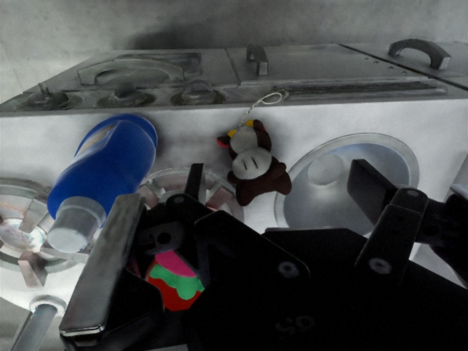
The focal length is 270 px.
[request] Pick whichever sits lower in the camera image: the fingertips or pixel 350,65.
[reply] The fingertips.
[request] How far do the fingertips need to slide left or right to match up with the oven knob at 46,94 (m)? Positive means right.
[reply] -0.201
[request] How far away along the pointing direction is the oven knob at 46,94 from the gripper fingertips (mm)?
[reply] 116
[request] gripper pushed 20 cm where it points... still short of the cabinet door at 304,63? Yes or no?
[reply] Yes.
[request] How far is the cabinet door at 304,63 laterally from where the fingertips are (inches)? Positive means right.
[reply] 3.7
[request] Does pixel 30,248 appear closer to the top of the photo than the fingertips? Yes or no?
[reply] No.
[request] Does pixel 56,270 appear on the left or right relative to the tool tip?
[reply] left
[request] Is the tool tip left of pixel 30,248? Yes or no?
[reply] No.
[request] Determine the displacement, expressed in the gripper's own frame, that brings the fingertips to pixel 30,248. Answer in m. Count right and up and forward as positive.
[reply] [-0.244, -0.133, 0.076]
